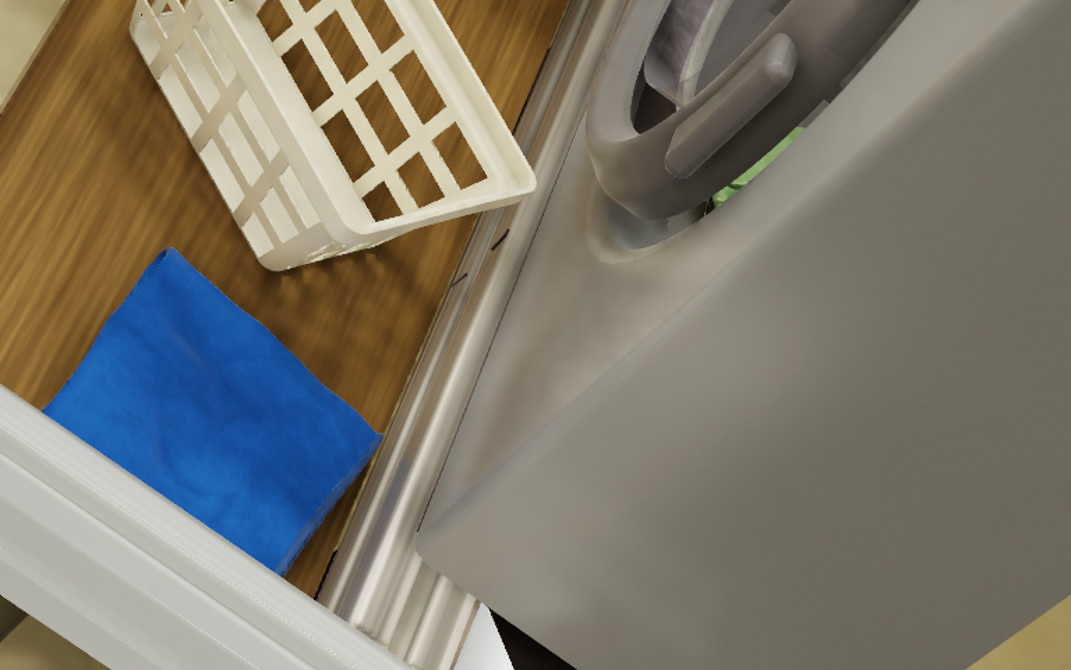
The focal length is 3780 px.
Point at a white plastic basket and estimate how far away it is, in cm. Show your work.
Position in the image: (232, 99)
Edge pixels: (206, 170), (451, 30)
Apparent size = sqrt((451 - 206)^2 + (170 - 30)^2) = 282 px
Actual size: about 10.2 cm
Distance from the camera = focal length * actual size / apparent size = 3780 * 10.2 / 282 = 136.7 cm
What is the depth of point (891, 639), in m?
1.21
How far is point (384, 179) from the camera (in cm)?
136.8
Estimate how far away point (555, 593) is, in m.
1.24
